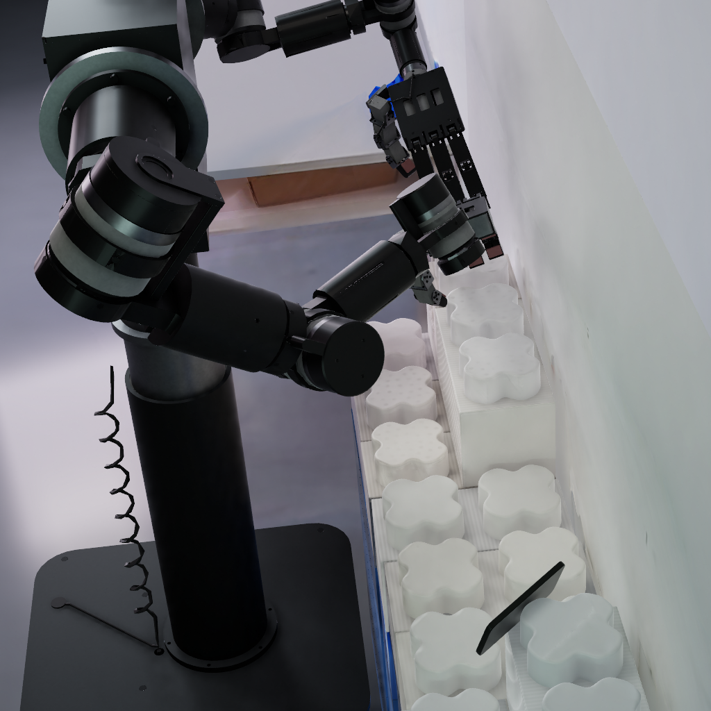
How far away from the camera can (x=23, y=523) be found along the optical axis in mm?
3758

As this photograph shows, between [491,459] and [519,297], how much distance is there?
13.23 inches

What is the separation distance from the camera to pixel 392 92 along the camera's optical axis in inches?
112.28

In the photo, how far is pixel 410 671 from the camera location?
2246 mm

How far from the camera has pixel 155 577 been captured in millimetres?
2975

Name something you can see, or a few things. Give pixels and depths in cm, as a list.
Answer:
- black phone (544,586): 207.6 cm

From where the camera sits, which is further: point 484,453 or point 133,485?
point 133,485

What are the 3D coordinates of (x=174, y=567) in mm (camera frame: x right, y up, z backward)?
(-301, -353, -2666)

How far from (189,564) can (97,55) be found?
961 millimetres

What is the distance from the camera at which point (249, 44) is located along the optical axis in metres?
2.884

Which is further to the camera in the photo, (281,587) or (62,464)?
(62,464)

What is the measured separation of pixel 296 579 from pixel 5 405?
1.478m

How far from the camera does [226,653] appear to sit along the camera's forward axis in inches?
108.79

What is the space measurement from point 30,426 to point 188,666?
145.0 centimetres

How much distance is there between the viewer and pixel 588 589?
235.5 cm

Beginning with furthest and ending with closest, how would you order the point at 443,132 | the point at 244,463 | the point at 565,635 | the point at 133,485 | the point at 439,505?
the point at 133,485
the point at 443,132
the point at 244,463
the point at 439,505
the point at 565,635

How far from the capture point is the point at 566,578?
2307 mm

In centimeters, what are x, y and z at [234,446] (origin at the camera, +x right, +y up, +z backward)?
(-19.4, -14.6, -256.6)
